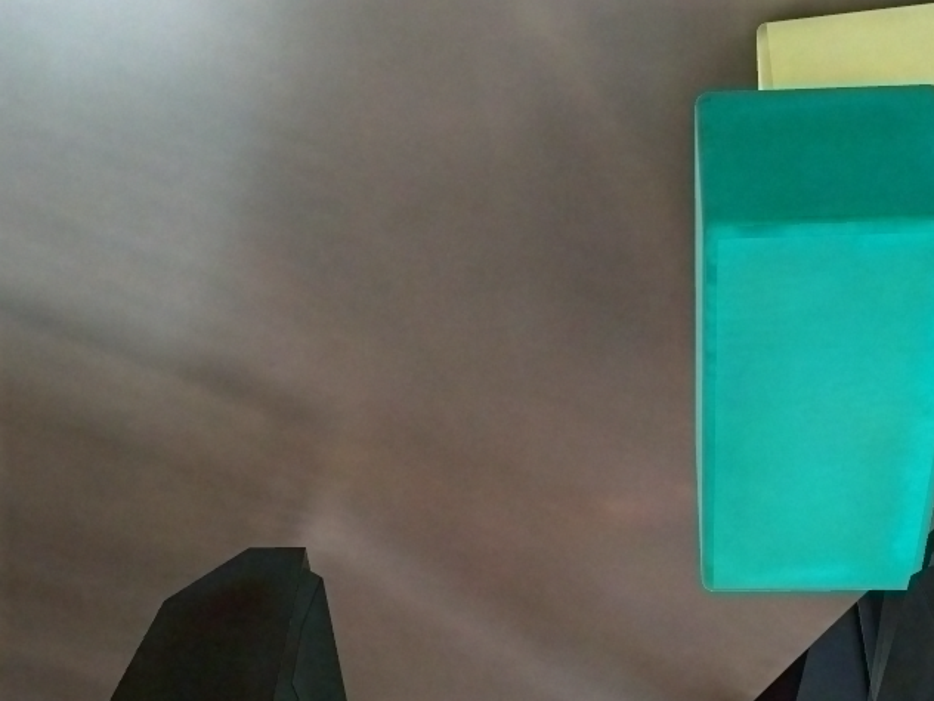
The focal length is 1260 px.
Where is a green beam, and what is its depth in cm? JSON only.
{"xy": [860, 206], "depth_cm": 13.1}
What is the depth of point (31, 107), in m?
0.19
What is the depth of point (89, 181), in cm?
19.7
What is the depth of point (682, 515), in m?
0.24
